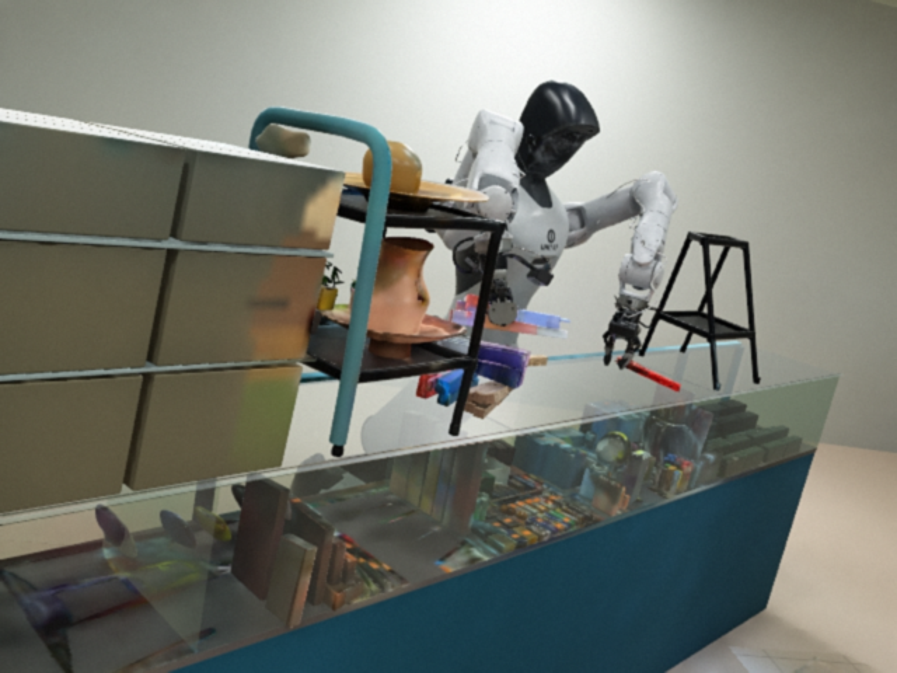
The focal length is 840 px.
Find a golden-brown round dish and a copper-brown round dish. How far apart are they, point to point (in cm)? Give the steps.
Golden-brown round dish: pixel (457, 192), depth ≈ 149.8 cm
Copper-brown round dish: pixel (442, 328), depth ≈ 153.2 cm
Gap in the image plane ≈ 24.4 cm
Depth gap = 153.2 - 149.8 = 3.4 cm
Straight-line distance = √(gap in the image plane² + depth gap²) = √(24.4² + 3.4²) = 24.6 cm
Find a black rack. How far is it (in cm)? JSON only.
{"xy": [693, 320], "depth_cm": 256.4}
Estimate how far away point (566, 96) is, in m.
2.14
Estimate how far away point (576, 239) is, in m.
2.47
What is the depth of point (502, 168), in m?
1.76
